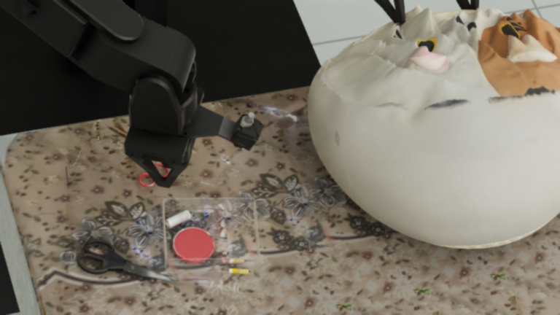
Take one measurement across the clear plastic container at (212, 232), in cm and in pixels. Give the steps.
True size ≈ 10.6 cm
Opposite edges: (163, 234), (258, 232)
Size in the image = sqrt((258 - 163)^2 + (234 - 232)^2) = 95 px
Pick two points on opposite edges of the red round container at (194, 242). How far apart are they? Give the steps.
True size ≈ 4.8 cm
Opposite edges: (172, 242), (215, 242)
Size in the image = 215 - 172 = 43 px
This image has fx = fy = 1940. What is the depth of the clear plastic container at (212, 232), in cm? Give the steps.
Distance from the camera = focal length * true size / size in the image = 1940 * 10.6 / 95 = 216.5 cm
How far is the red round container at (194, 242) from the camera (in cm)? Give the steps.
Distance from the camera = focal length * true size / size in the image = 1940 * 4.8 / 43 = 216.6 cm
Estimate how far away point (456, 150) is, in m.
2.063
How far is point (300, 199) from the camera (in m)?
2.216
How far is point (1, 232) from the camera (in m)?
2.313
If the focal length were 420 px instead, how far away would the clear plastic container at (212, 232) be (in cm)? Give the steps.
Distance from the camera = focal length * true size / size in the image = 420 * 10.6 / 95 = 46.9 cm
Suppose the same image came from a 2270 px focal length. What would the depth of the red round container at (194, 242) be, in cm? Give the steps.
Distance from the camera = focal length * true size / size in the image = 2270 * 4.8 / 43 = 253.4 cm
